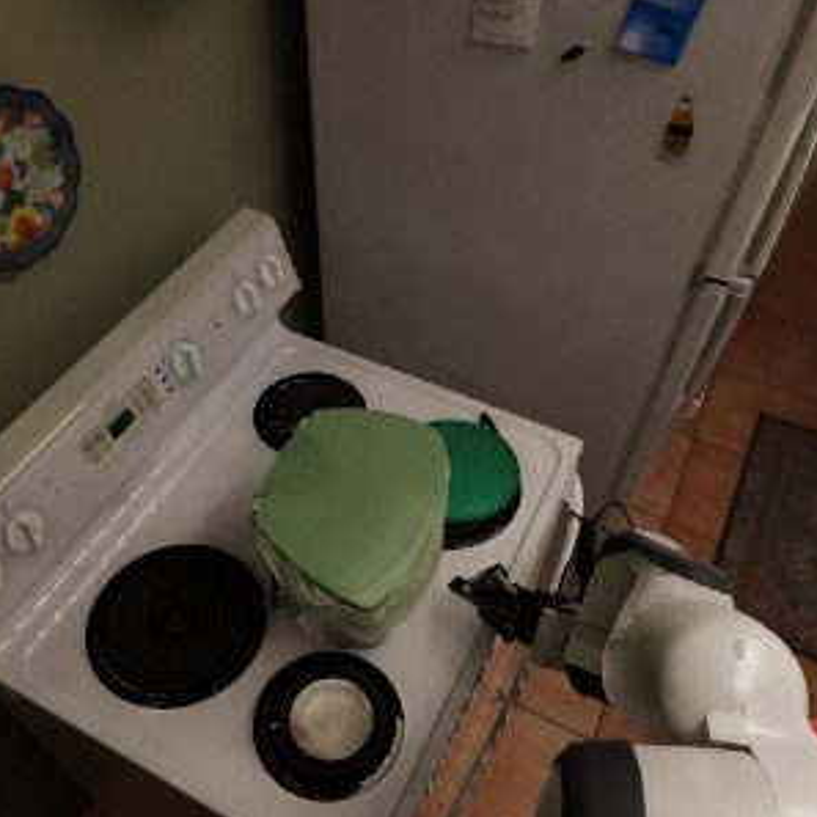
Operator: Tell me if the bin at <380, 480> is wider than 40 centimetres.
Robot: no
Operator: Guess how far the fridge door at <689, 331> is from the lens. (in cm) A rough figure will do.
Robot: The camera is 130 centimetres from the fridge door at <689, 331>.
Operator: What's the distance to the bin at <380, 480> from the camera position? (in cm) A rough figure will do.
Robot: It's about 95 centimetres away.
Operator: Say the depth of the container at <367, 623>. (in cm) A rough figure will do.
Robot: I'd say 89 centimetres.
